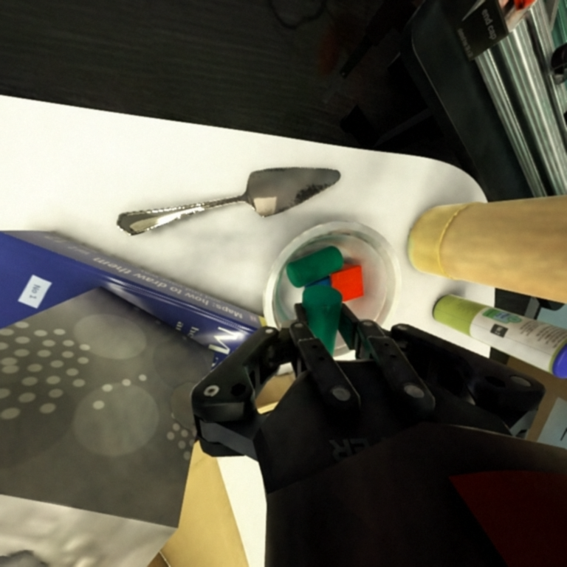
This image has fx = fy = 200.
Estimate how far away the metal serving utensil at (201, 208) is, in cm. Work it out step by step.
Real span ≈ 22.8 cm
Edges: (119, 229), (340, 173)
Span in pixels = sqrt((340 - 119)^2 + (229 - 173)^2) = 228 px
Distance = focal length * real span / span in pixels = 200 * 22.8 / 228 = 20.0 cm
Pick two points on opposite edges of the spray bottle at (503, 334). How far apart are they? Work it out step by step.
Real span ≈ 4.9 cm
Edges: (496, 349), (513, 313)
Span in pixels = sqrt((513 - 496)^2 + (349 - 313)^2) = 40 px
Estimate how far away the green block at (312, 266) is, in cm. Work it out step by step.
Real span ≈ 6.6 cm
Edges: (288, 277), (341, 254)
Span in pixels = sqrt((341 - 288)^2 + (277 - 254)^2) = 58 px
Distance = focal length * real span / span in pixels = 200 * 6.6 / 58 = 22.8 cm
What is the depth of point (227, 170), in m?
0.204
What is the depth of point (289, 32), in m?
0.802
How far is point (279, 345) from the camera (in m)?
0.113
